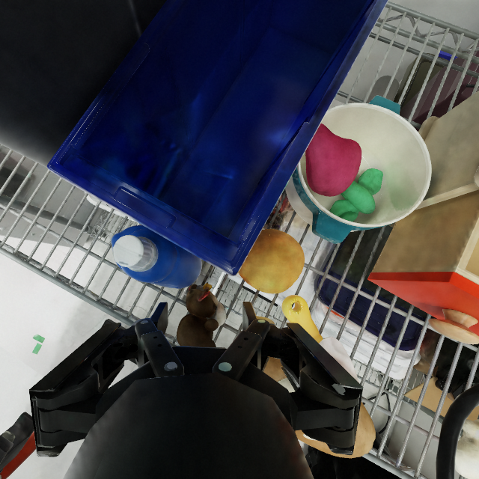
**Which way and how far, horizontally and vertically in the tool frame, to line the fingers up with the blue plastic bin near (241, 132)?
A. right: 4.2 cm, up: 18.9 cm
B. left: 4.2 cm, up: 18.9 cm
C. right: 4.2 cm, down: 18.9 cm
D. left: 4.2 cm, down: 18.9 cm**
A

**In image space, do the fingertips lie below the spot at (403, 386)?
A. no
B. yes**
A

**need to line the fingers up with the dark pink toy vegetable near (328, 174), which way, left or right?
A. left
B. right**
B

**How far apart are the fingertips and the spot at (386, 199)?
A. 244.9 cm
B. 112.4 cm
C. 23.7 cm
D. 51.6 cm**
C

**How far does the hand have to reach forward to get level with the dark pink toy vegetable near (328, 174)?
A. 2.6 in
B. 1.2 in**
B

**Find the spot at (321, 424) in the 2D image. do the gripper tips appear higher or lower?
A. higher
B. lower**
A

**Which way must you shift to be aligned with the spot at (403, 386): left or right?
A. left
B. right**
B

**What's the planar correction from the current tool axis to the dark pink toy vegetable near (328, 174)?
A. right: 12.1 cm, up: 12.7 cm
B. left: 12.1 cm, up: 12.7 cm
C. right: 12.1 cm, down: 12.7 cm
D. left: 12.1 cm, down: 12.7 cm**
A

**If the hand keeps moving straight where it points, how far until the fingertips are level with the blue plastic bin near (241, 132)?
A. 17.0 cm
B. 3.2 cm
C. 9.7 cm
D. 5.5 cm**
C

